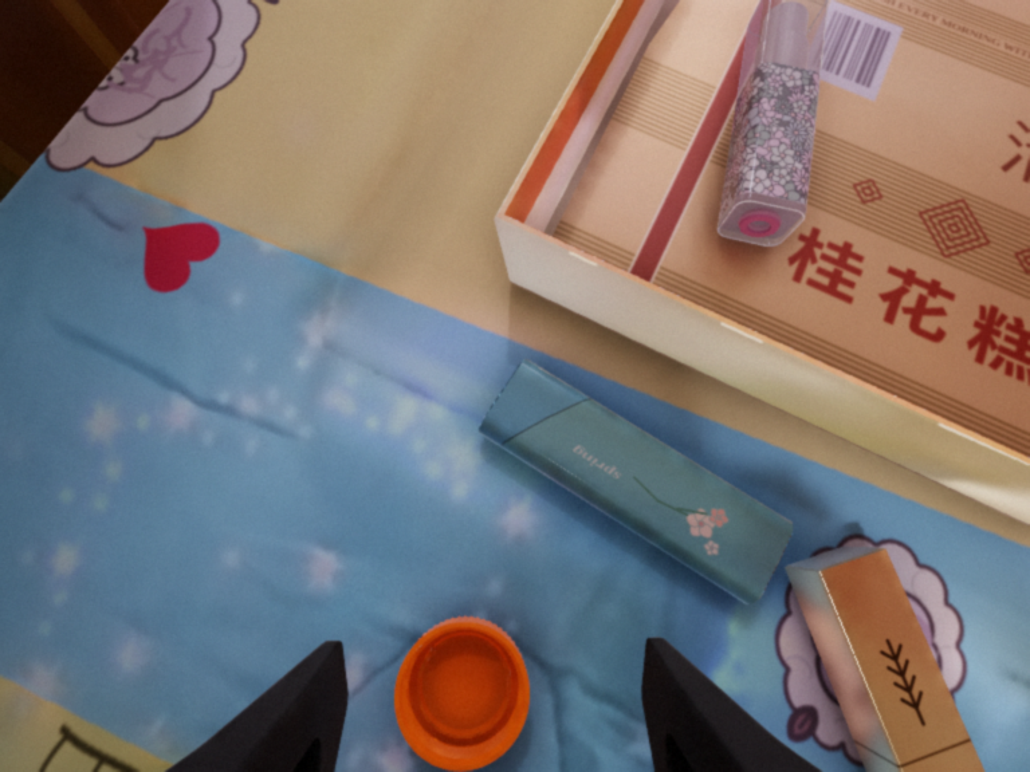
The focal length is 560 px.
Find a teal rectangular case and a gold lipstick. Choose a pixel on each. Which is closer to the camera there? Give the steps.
Teal rectangular case: at (538, 418), depth ≈ 14.5 cm
Gold lipstick: at (922, 729), depth ≈ 12.3 cm
Compare the depths: 12.3 < 14.5
Closer: gold lipstick
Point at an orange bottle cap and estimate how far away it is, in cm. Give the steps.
Position in the image: (451, 720)
Opposite edges: (394, 693), (529, 693)
Apparent size = 529 - 394 = 135 px
Actual size ≈ 3.1 cm
Distance = focal length · actual size / apparent size = 560 · 3.1 / 135 = 12.9 cm
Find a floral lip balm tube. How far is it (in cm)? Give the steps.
Position in the image: (777, 127)
Opposite edges: (733, 114), (815, 126)
Apparent size = √((815 - 733)² + (126 - 114)²) = 83 px
Actual size ≈ 2.5 cm
Distance = focal length · actual size / apparent size = 560 · 2.5 / 83 = 16.9 cm
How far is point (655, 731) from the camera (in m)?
0.094
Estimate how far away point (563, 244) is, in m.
0.132
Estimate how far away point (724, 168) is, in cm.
17.5
